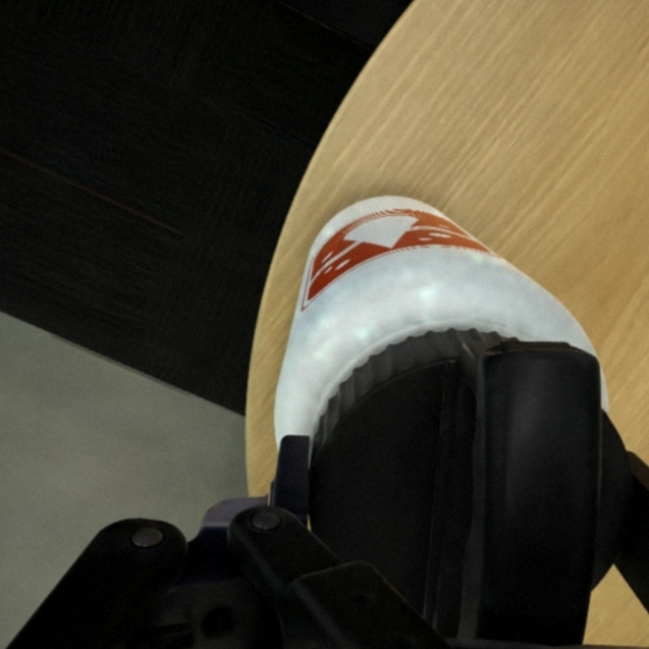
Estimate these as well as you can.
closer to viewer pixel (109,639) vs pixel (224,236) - Pixel (109,639)
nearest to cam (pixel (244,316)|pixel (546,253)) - Pixel (546,253)
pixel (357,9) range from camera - 919 millimetres
